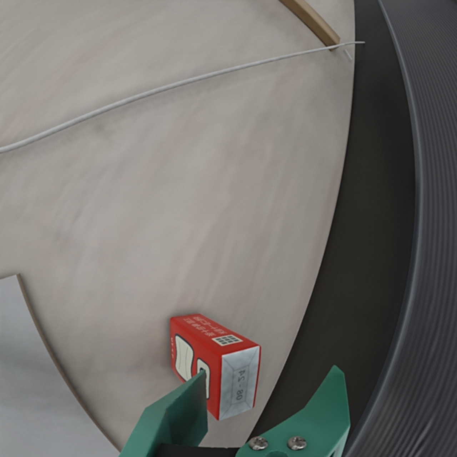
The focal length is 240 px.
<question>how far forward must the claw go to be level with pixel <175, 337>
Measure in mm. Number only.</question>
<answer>56</answer>
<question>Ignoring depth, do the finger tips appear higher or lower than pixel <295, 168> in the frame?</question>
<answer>lower</answer>
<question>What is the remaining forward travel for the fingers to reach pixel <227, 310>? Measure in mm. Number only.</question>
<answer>97</answer>
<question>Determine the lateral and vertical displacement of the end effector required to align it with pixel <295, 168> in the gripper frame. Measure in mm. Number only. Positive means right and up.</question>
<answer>[70, 169]</answer>
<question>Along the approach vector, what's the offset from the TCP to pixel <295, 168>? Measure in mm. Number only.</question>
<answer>128</answer>
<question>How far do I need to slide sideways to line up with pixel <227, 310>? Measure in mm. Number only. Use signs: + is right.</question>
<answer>-3</answer>
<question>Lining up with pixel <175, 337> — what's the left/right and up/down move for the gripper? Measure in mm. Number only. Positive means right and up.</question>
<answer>[-41, 12]</answer>
